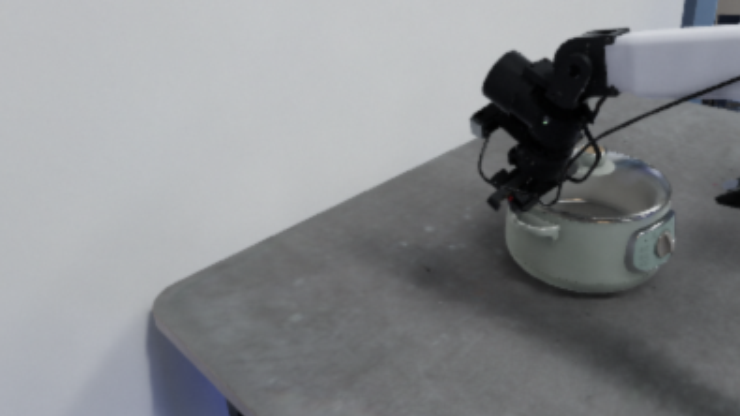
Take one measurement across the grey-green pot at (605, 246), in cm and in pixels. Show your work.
True size ≈ 23.6 cm
Endpoints: (509, 251), (674, 244)
Apparent size = √((674 - 509)² + (251 - 244)²) = 165 px
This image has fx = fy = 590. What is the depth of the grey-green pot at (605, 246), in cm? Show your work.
Distance = focal length · true size / apparent size = 590 · 23.6 / 165 = 84.4 cm
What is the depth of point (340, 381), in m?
0.73
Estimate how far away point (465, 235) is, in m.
1.03
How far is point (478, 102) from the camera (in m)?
1.41
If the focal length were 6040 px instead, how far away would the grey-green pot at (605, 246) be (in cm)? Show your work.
Distance = focal length · true size / apparent size = 6040 · 23.6 / 165 = 863.9 cm
